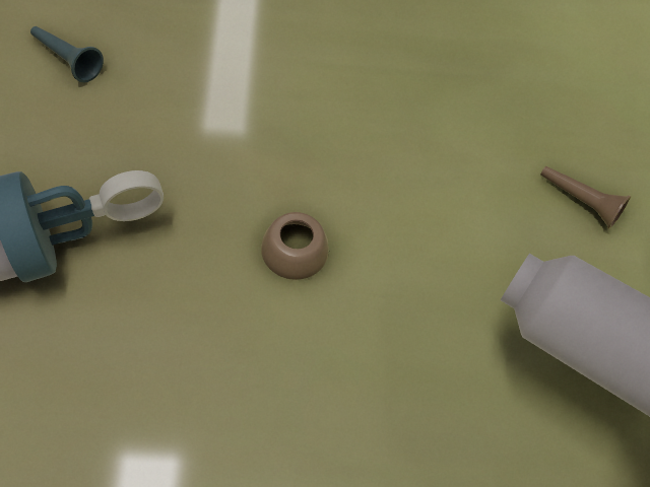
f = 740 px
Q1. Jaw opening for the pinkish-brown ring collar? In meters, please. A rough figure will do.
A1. 0.04 m

